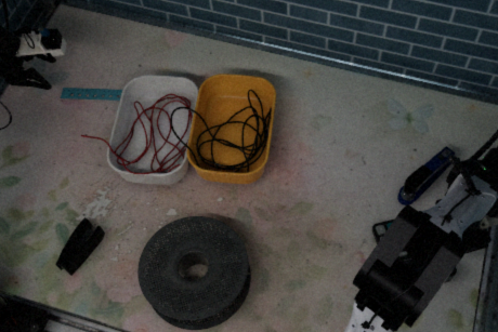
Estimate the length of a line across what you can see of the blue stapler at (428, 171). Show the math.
Real span ≈ 15.6 cm
Edges: (398, 202), (451, 149)
Apparent span = √((451 - 398)² + (202 - 149)²) = 75 px
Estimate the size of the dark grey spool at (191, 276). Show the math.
Real span ≈ 20.0 cm
Edges: (156, 312), (235, 232)
Apparent span = √((235 - 156)² + (312 - 232)²) = 112 px
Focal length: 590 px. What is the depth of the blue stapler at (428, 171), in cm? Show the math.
Distance = focal length · real span / apparent span = 590 · 15.6 / 75 = 122.7 cm
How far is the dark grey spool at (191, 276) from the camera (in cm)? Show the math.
Distance = focal length · real span / apparent span = 590 · 20.0 / 112 = 105.4 cm
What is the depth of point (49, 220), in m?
1.190
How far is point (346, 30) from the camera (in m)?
1.298
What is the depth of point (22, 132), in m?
1.287
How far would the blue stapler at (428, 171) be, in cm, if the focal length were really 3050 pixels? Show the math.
Distance = focal length · real span / apparent span = 3050 · 15.6 / 75 = 634.4 cm
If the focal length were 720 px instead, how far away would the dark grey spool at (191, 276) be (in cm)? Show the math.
Distance = focal length · real span / apparent span = 720 · 20.0 / 112 = 128.6 cm
